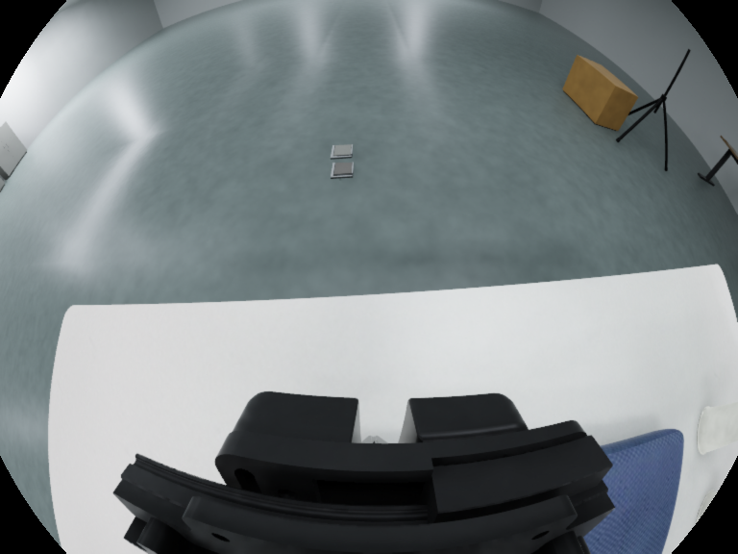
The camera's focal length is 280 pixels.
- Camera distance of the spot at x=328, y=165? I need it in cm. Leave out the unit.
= 136.4
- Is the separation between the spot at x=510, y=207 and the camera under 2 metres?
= yes
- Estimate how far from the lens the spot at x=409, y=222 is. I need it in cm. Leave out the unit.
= 119.8
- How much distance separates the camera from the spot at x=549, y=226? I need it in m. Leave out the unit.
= 1.201
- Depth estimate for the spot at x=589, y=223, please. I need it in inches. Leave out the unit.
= 48.0
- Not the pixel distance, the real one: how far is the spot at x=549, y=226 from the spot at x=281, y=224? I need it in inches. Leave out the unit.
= 50.9
